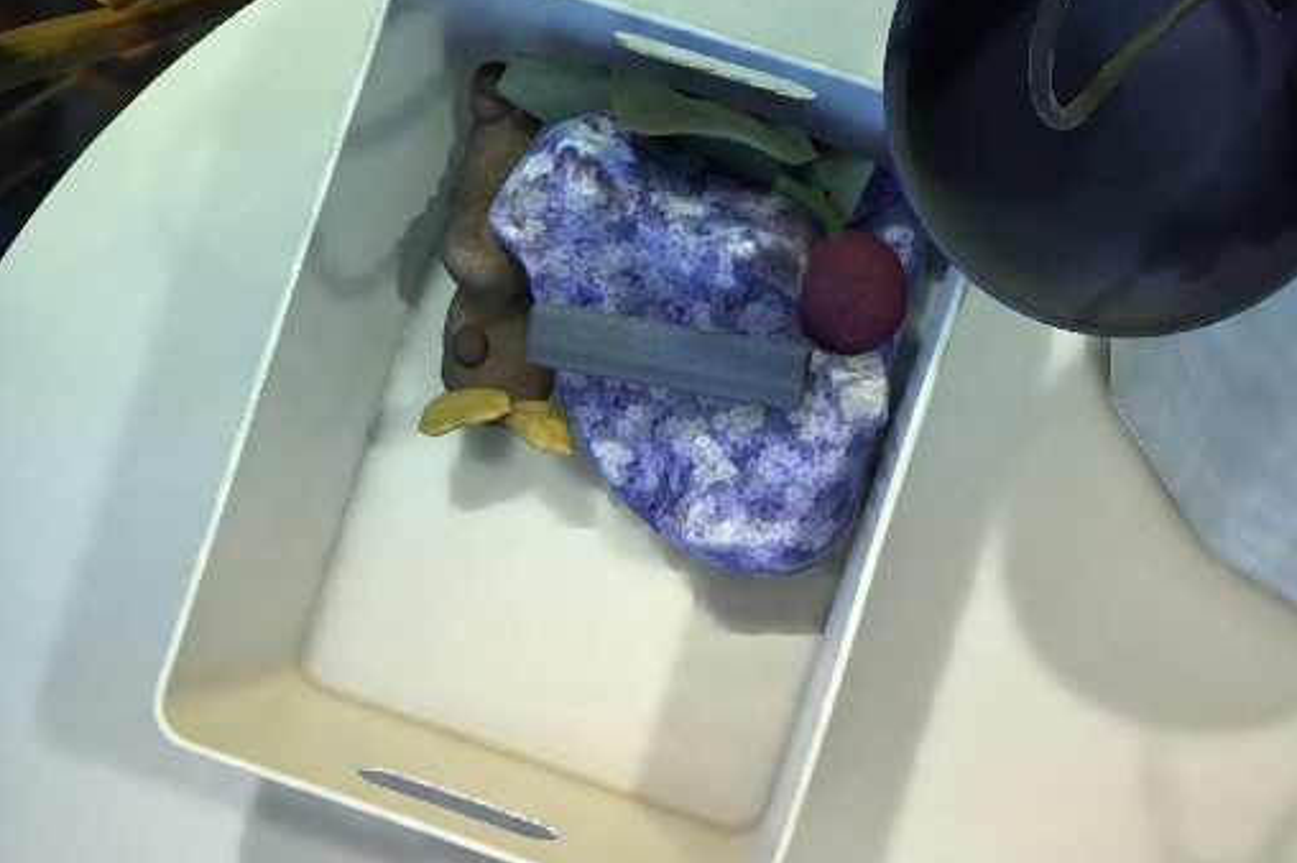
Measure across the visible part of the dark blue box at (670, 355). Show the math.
Physical size ~ 13.2 cm
Opposite edges: (528, 331), (806, 379)
Size in the image = sqrt((806 - 528)**2 + (379 - 331)**2) = 282 px
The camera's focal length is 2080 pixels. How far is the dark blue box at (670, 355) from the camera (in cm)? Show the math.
Depth = focal length * physical size / size in the image = 2080 * 13.2 / 282 = 97.4 cm
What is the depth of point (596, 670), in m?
1.084
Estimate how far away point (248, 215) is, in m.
1.125
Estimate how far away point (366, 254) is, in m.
1.017
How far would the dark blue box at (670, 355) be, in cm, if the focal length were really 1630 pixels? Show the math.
Depth = focal length * physical size / size in the image = 1630 * 13.2 / 282 = 76.3 cm
